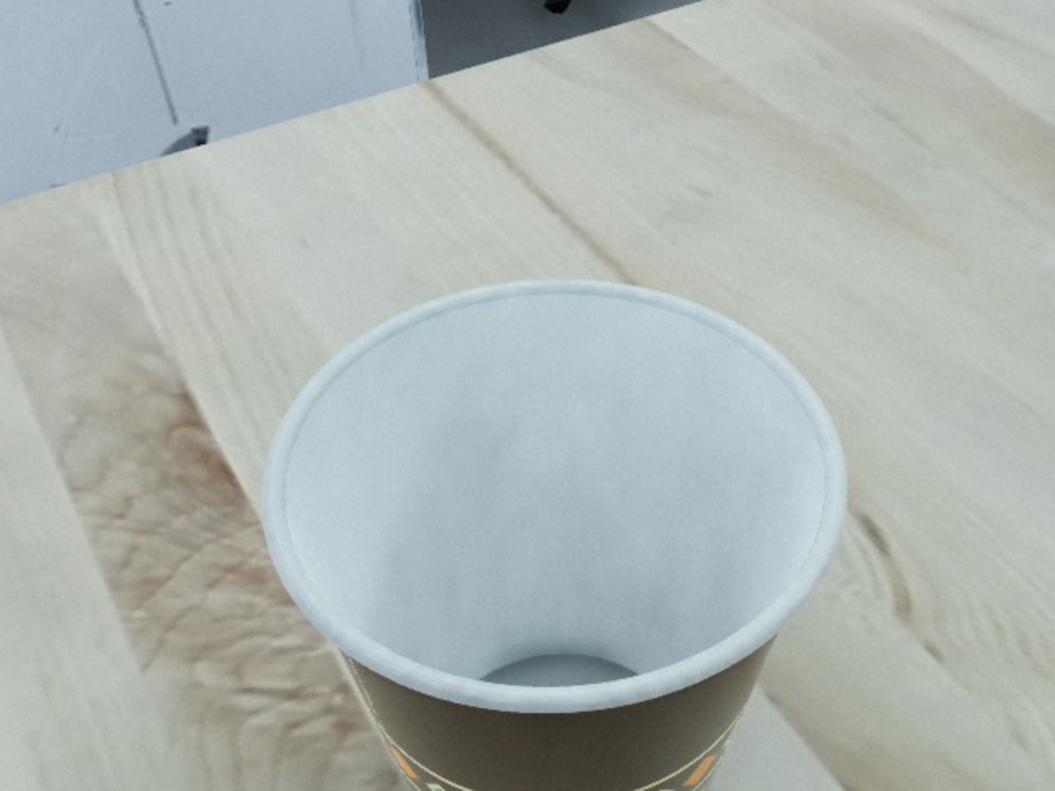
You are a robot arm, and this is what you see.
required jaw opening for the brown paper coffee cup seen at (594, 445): 0.08 m.
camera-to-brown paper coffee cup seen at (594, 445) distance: 0.22 m.
